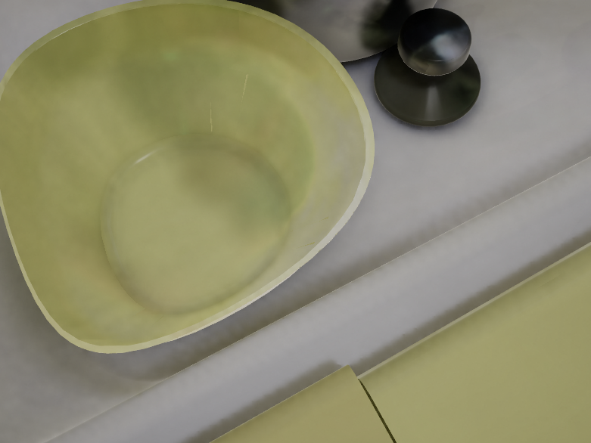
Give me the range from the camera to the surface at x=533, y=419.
10.4cm
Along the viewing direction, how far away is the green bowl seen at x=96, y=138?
31.9cm
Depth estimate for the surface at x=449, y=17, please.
30.7cm
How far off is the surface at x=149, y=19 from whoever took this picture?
29.5cm
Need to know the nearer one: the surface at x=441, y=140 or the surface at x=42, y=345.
the surface at x=42, y=345
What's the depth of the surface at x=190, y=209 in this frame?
32.3cm
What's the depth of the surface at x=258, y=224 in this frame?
31.8cm
